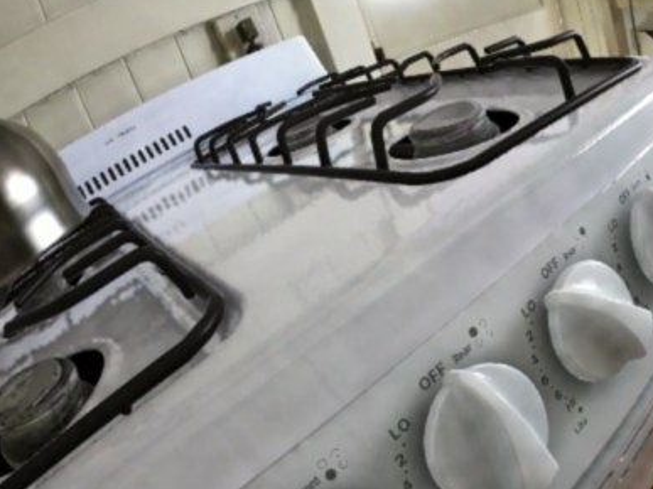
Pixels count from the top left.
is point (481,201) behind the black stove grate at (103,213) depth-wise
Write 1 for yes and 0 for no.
0
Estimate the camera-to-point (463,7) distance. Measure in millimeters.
1116
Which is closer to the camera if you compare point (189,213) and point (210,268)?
point (210,268)
